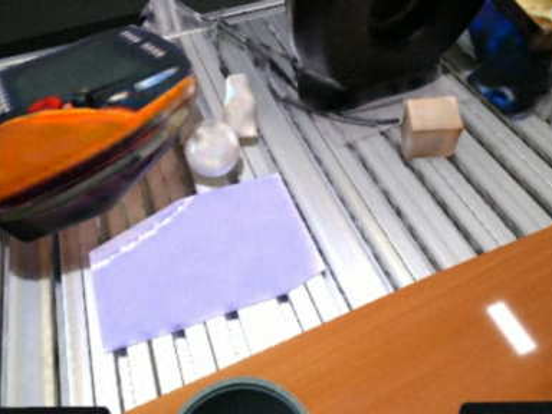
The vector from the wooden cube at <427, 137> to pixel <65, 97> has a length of 35.5 cm.
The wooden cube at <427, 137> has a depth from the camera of 40.0 cm.
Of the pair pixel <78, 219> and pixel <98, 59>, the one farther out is pixel <98, 59>.
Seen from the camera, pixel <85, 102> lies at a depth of 35.0 cm.
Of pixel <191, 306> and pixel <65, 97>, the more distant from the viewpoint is pixel <65, 97>.
